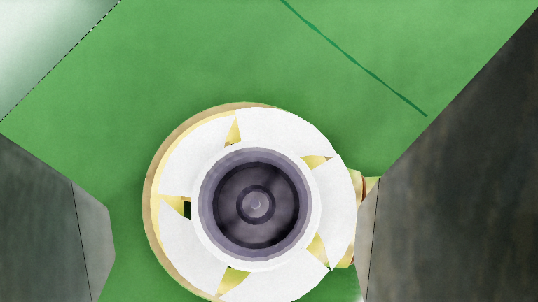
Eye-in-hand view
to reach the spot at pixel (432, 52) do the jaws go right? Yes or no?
Yes.
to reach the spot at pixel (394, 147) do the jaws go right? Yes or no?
Yes.
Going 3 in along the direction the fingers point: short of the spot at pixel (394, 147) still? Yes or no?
No.
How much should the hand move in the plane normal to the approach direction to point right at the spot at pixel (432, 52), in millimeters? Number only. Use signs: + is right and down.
54, -16
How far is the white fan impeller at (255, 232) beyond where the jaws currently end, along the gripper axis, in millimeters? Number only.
6
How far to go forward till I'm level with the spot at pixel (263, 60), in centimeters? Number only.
5.8
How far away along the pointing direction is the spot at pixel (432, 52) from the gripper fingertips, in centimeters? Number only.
5.9
